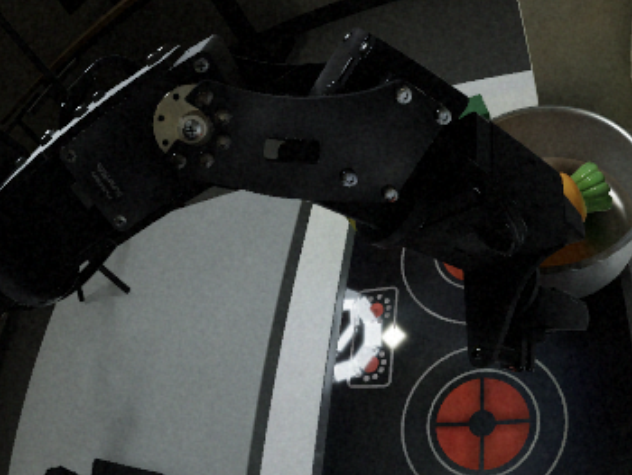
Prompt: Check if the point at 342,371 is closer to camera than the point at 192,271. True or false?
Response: true

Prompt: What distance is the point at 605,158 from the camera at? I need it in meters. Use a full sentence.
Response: The estimated depth of the point at 605,158 from the camera is 0.220 m.

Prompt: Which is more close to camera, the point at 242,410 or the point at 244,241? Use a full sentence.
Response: Out of the point at 242,410 and the point at 244,241, closest to the camera is the point at 242,410.

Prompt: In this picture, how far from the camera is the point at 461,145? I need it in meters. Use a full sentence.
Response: The point at 461,145 sits 0.113 m from the camera.

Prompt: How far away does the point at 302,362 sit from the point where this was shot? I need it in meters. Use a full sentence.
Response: From the viewpoint of this photo, the point at 302,362 is 0.282 m away.

